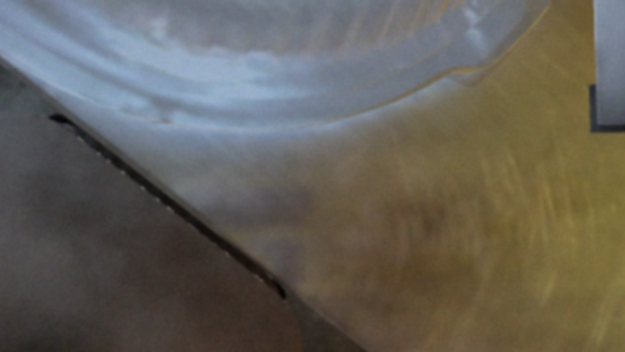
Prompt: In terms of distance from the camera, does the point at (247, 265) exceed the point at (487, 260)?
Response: yes

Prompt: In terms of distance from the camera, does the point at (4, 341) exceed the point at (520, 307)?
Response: yes

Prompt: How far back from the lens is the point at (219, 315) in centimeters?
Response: 63.6 cm

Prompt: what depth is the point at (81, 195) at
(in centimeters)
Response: 61.2 cm

